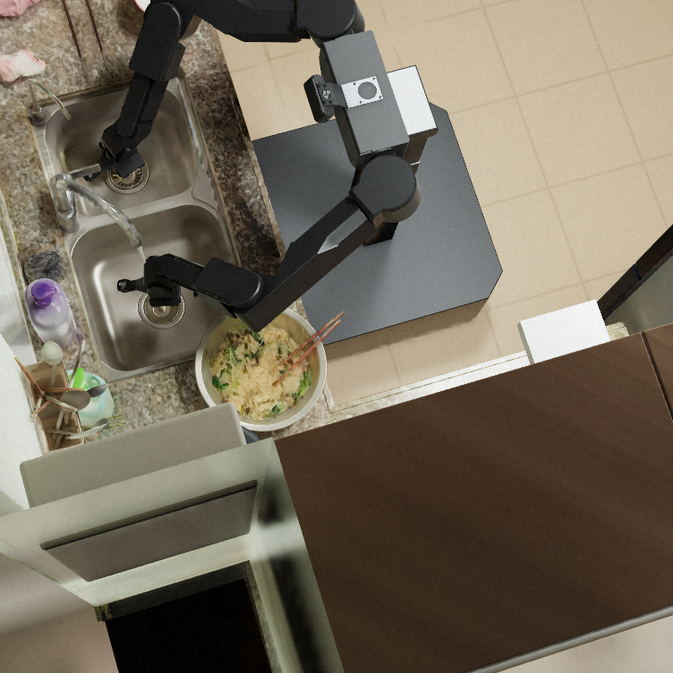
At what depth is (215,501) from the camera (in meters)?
1.814

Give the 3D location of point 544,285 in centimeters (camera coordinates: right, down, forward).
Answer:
(60.1, -14.9, 409.3)

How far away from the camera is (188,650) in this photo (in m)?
3.046

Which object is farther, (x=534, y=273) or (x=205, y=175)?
(x=534, y=273)

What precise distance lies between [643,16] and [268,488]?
2966mm

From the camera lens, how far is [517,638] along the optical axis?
5.441ft

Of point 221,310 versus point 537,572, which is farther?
point 221,310

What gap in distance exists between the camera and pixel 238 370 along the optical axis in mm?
3126

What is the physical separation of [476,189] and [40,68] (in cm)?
140.6

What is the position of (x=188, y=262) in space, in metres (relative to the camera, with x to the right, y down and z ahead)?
(-0.320, -0.159, 3.057)

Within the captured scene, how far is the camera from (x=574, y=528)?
1.694m

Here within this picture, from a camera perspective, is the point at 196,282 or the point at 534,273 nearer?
the point at 196,282

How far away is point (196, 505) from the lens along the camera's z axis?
1.793 metres

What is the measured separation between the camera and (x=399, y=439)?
1704mm

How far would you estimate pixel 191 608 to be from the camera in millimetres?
3067

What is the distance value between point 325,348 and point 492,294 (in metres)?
0.579

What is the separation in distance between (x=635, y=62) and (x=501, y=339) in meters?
0.973
